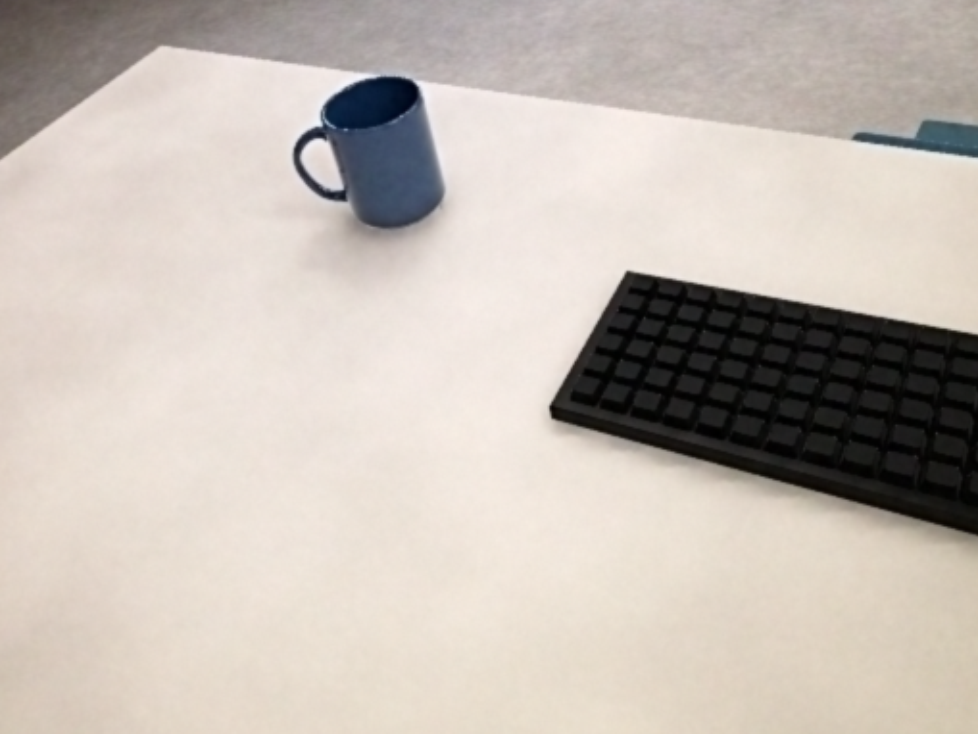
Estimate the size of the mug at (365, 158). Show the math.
True span ~ 11.7 cm
Opposite edges: (347, 85), (383, 230)
Span in the image = sqrt((383 - 347)**2 + (230 - 85)**2) = 149 px
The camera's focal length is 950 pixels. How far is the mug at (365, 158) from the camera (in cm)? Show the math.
Distance = focal length * true span / span in the image = 950 * 11.7 / 149 = 74.6 cm
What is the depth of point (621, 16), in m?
2.466
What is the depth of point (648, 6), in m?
2.473
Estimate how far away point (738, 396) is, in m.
0.539
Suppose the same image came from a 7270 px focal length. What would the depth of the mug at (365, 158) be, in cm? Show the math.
Distance = focal length * true span / span in the image = 7270 * 11.7 / 149 = 570.9 cm
